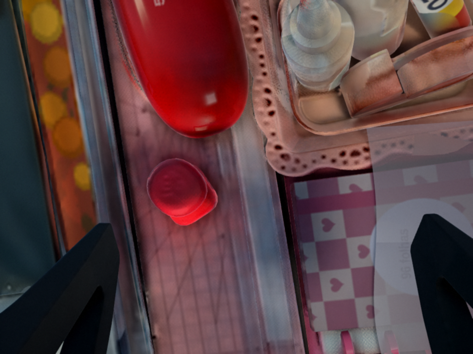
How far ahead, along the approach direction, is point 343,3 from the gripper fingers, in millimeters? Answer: Roughly 139 mm.
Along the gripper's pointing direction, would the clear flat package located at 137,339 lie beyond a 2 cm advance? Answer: Yes.
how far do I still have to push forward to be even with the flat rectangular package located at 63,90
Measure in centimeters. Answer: 13.8 cm in the pointing direction.
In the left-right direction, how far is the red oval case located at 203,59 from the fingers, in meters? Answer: About 0.026 m to the left.
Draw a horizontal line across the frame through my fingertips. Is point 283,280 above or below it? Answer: In the frame, point 283,280 is below the fingertips.
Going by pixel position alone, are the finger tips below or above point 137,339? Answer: The finger tips appear above point 137,339 in the frame.
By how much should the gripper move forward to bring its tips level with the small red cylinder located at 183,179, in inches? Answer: The small red cylinder located at 183,179 is 4.4 in ahead.
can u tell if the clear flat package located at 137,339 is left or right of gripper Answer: Left.
